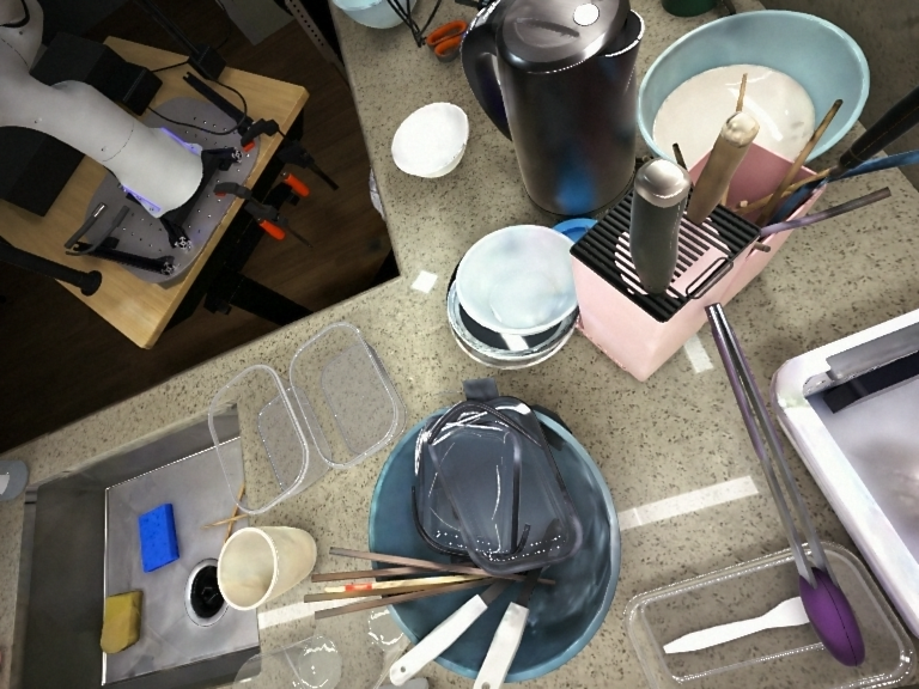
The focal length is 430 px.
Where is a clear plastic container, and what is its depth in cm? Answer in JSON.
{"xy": [369, 409], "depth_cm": 62.8}
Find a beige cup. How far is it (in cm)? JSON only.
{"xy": [253, 574], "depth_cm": 57.0}
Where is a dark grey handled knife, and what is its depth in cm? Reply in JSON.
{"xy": [659, 231], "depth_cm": 22.5}
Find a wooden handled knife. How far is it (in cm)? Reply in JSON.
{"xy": [741, 134], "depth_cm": 21.1}
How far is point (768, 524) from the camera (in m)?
0.44
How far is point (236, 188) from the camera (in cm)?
91.0
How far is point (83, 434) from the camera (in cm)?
82.0
